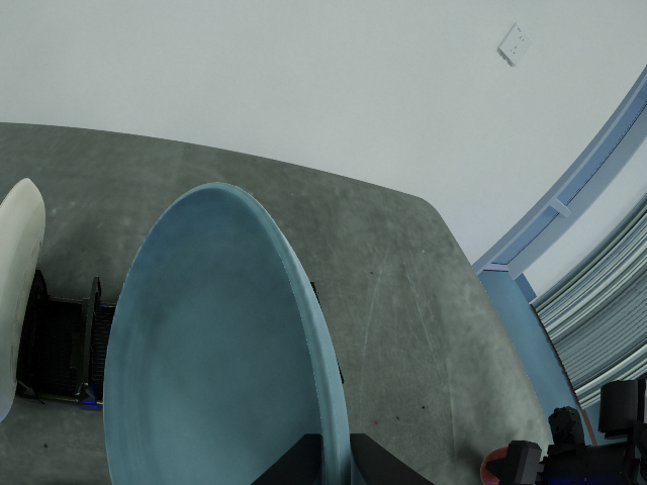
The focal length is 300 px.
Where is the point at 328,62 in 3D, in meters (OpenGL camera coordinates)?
(0.008, 0.325, -0.475)

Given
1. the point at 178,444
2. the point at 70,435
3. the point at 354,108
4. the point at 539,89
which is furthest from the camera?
the point at 539,89

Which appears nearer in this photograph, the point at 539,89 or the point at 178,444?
the point at 178,444

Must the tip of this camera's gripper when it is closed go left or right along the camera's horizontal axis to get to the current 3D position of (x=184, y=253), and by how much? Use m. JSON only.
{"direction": "left", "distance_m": 0.078}

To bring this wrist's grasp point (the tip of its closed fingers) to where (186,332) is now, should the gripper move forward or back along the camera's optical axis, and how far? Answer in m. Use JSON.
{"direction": "forward", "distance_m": 0.073}

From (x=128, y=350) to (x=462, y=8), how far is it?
71.4 centimetres

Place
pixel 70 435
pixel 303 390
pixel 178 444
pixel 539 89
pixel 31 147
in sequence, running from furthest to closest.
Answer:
pixel 539 89 → pixel 31 147 → pixel 70 435 → pixel 178 444 → pixel 303 390

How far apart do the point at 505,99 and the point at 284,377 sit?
2.725 ft

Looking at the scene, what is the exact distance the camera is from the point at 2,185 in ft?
0.849

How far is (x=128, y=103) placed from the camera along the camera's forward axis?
0.419 m

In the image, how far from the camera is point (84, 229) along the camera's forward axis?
1.007 feet

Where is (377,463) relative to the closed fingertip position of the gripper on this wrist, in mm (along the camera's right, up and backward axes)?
(8, 11, 17)

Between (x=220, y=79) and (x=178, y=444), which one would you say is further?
(x=220, y=79)

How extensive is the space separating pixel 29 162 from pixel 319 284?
1.727 feet

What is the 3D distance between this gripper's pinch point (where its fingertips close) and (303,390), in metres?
0.021

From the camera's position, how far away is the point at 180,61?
39.8 centimetres

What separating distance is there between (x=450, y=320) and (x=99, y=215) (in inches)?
24.14

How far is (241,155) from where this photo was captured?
571 mm

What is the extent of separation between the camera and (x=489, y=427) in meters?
0.389

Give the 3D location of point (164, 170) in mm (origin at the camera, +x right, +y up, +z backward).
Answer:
(-267, 121, -445)

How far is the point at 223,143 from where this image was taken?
553 mm

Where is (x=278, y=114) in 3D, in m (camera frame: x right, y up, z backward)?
(-0.086, 0.246, -0.537)

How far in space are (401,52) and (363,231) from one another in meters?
0.367

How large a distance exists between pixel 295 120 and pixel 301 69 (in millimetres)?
109

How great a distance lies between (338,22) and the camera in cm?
41.8

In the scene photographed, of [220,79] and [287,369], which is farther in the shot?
[220,79]

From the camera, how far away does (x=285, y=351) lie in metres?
0.088
